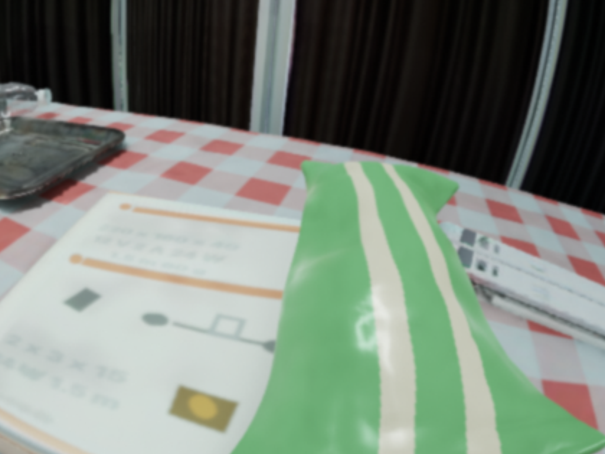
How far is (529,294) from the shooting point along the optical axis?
8.11 inches

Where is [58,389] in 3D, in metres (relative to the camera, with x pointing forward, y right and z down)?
(0.095, -0.082, 0.057)

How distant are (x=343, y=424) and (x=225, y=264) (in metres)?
0.106

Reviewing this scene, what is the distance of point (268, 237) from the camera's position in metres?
0.196

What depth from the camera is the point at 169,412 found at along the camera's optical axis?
0.101m

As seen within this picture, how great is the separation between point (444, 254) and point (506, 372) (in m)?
0.048

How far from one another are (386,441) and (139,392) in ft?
0.263

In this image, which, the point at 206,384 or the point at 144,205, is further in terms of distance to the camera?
the point at 144,205

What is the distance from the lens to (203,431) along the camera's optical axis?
0.321 ft

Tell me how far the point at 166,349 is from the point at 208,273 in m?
0.048

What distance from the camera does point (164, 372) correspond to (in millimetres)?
114

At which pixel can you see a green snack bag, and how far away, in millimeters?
(365, 263), 113 millimeters

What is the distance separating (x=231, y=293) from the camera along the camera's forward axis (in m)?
0.155

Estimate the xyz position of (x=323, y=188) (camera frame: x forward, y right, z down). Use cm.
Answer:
(18.5, 1.1, -2.0)

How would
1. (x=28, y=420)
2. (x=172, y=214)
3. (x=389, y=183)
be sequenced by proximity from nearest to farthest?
(x=28, y=420), (x=389, y=183), (x=172, y=214)

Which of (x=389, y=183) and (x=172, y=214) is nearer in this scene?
(x=389, y=183)

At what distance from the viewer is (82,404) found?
0.094m

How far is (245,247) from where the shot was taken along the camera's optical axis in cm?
18.5
